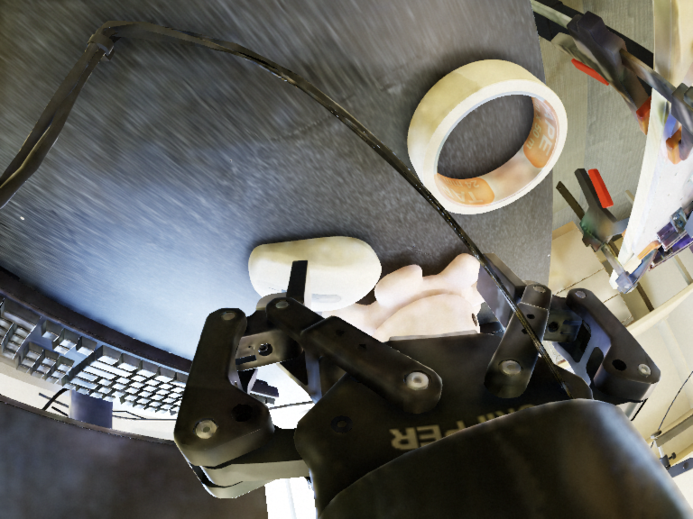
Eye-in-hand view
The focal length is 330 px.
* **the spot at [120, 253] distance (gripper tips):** 18cm.
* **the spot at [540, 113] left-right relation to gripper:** Right.
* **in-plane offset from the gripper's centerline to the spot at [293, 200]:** Left 5cm, up 3cm.
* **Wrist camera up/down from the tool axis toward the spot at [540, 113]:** Up.
